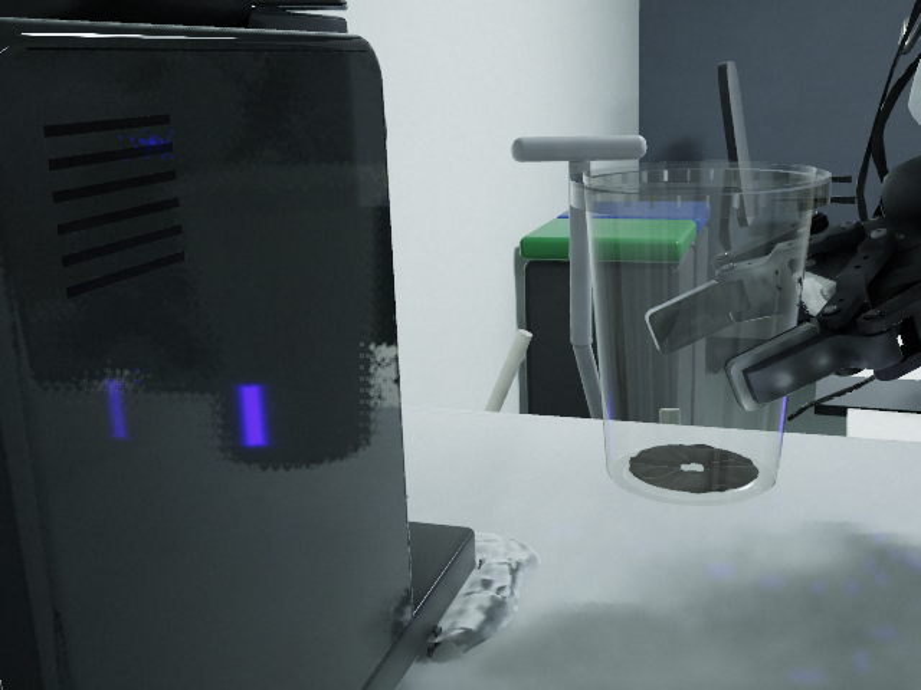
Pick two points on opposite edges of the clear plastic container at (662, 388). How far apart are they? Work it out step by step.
True size ≈ 15.5 cm
Edge pixels: (700, 161), (700, 505)
Size in pixels = 505 − 161 = 344 px
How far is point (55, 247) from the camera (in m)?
0.200
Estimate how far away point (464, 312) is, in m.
2.233
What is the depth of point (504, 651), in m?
0.416
